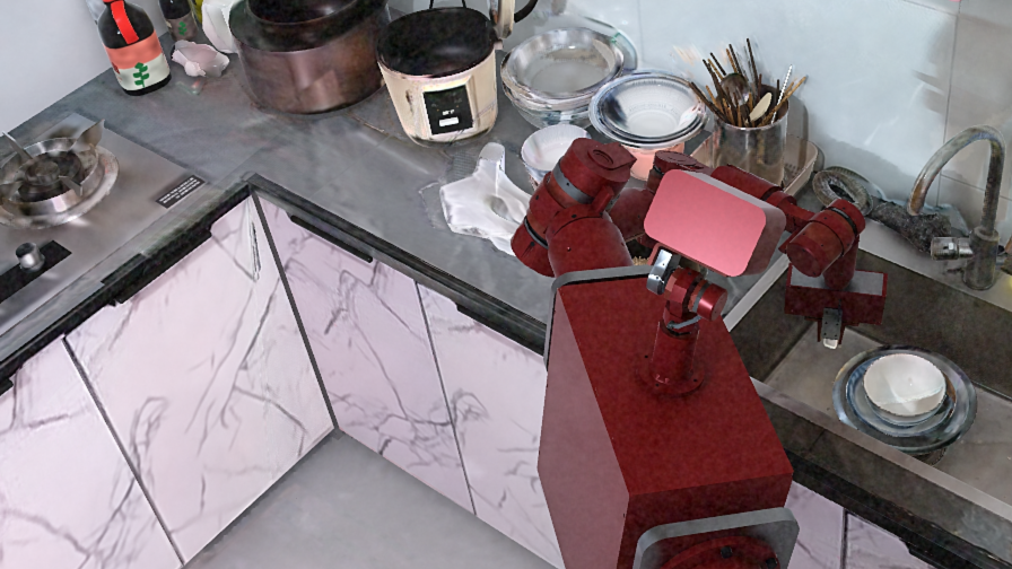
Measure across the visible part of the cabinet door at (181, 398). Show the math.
Actual span ≈ 44.0 cm
Opposite edges: (113, 435), (301, 334)
Span in the image = √((301 - 113)² + (435 - 334)²) = 213 px
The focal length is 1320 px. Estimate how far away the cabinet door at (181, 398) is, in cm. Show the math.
Depth = focal length × actual span / span in the image = 1320 × 44.0 / 213 = 272.7 cm
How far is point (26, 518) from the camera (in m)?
2.342
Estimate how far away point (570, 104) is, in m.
2.357
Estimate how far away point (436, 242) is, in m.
2.284
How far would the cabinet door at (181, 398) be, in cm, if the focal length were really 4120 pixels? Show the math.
Depth = focal length × actual span / span in the image = 4120 × 44.0 / 213 = 851.1 cm
